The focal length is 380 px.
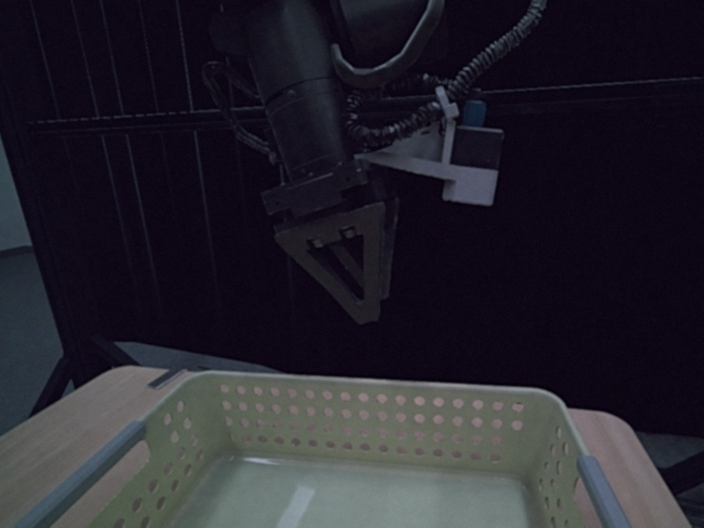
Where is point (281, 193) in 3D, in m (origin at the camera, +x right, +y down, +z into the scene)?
(-0.040, -0.041, 0.224)

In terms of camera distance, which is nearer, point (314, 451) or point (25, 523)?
point (25, 523)

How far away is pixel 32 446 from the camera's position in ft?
1.256

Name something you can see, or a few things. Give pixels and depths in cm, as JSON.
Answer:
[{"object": "light green plastic basket", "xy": [254, 483], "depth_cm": 31.1}]

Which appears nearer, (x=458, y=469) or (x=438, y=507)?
(x=438, y=507)

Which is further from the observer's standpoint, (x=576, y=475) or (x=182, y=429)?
(x=182, y=429)

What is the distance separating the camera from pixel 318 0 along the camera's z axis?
23.7cm

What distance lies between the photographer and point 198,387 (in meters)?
0.326

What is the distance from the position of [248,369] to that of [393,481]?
1.476 m

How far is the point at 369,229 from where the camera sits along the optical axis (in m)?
0.223

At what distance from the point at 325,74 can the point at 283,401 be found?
0.815 feet

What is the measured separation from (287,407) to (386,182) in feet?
0.657

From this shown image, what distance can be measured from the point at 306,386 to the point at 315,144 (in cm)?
18.9

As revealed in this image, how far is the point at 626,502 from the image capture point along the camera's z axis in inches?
10.39

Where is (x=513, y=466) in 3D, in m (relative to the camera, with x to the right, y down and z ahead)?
(0.128, 0.159, 0.286)

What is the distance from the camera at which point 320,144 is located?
0.235m

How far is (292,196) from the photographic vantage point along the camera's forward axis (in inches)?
8.74

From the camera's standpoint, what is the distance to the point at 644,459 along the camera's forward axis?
299mm
